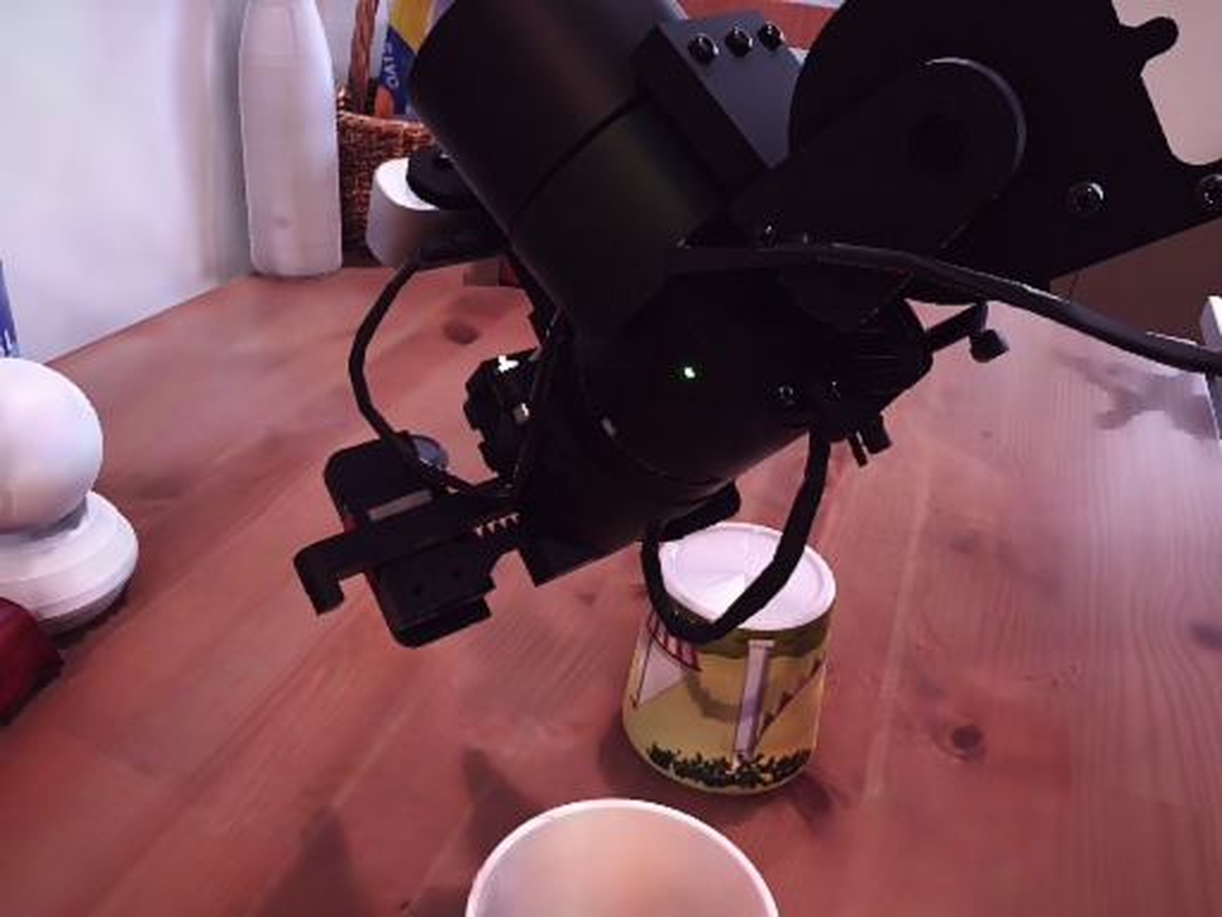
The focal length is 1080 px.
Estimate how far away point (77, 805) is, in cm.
39.1
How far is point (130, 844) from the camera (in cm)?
37.9
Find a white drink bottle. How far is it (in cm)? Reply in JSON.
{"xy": [297, 111], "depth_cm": 78.4}
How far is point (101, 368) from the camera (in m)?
0.690
